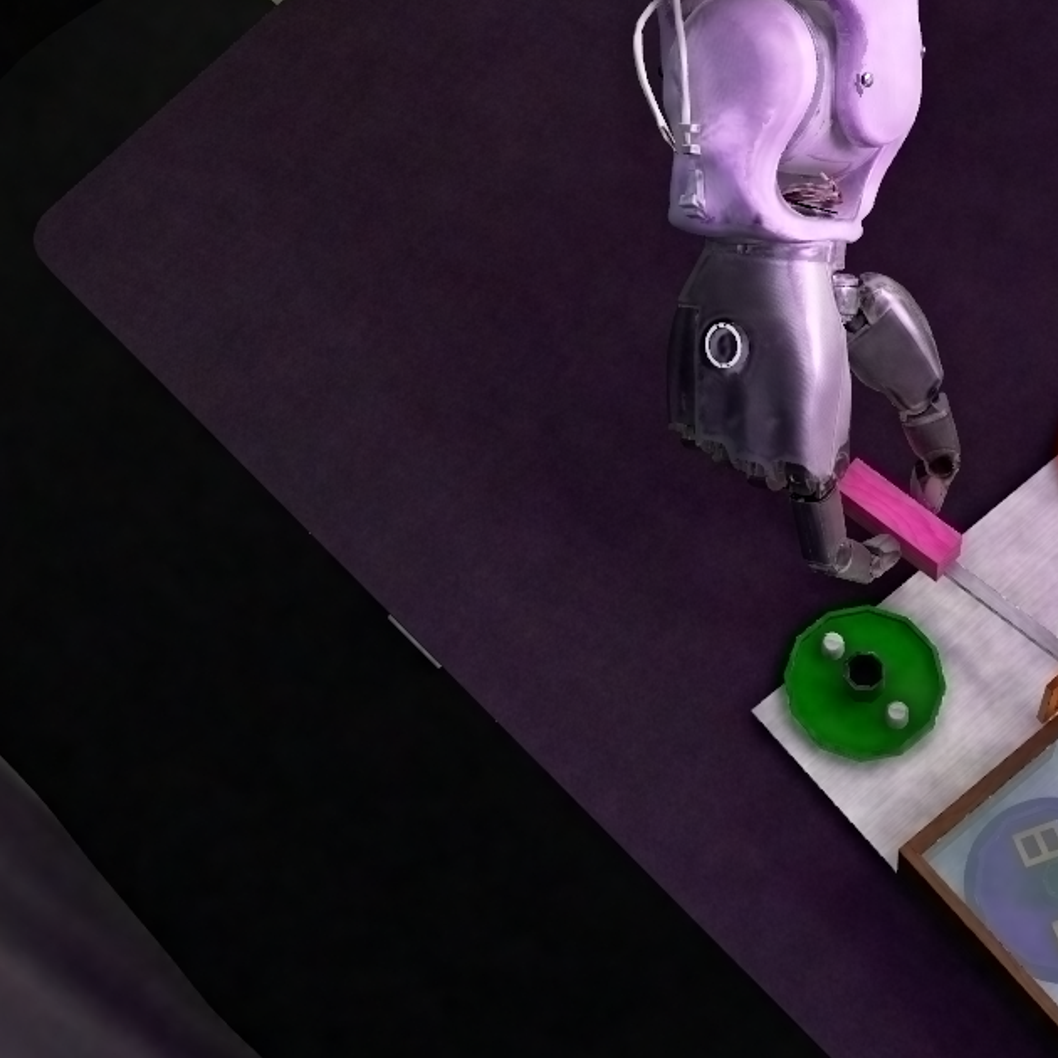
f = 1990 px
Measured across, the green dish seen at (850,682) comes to 74 mm.
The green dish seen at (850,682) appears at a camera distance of 944 mm.
